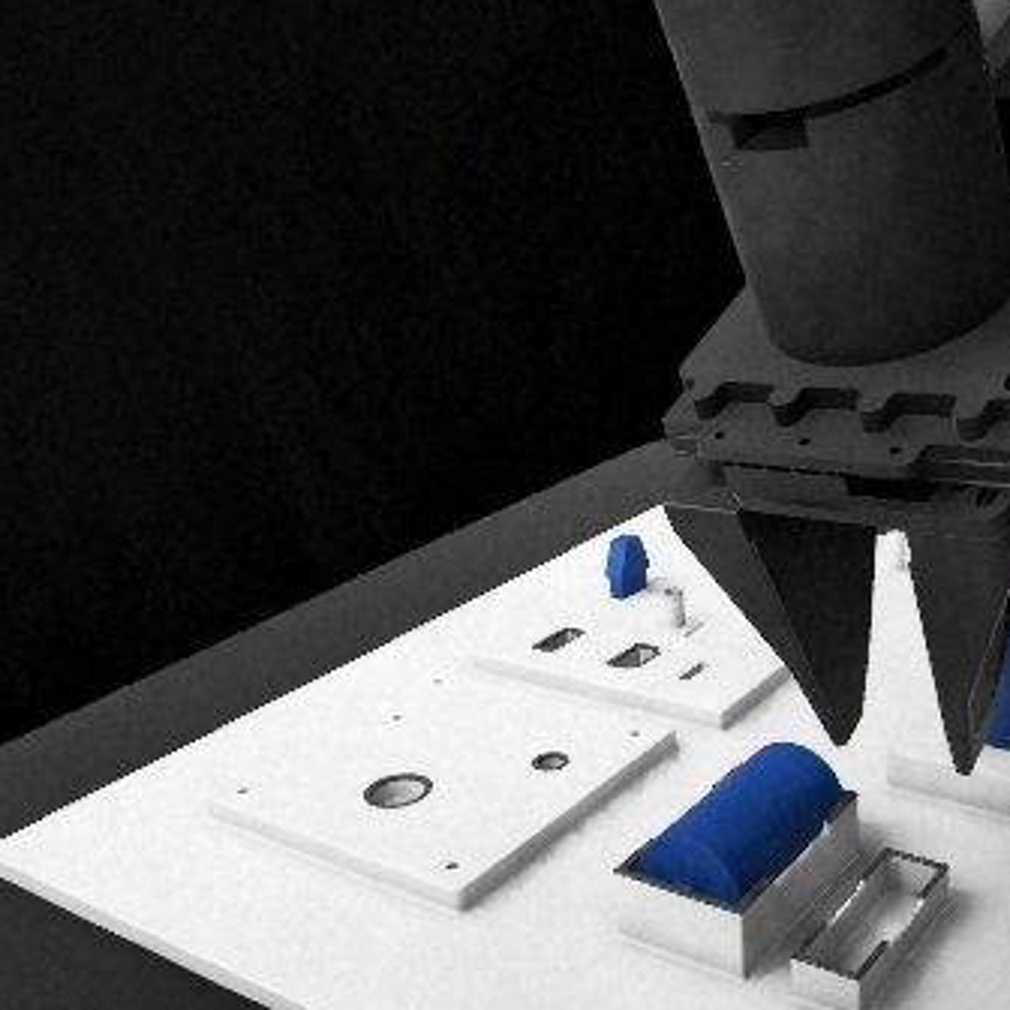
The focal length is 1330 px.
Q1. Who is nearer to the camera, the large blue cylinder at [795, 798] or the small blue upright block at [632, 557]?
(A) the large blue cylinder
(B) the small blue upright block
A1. A

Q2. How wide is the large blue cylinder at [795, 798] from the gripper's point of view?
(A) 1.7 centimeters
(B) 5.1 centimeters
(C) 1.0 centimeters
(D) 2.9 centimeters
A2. D

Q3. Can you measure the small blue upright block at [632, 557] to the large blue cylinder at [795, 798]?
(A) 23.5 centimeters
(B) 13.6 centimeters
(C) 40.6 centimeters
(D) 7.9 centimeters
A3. A

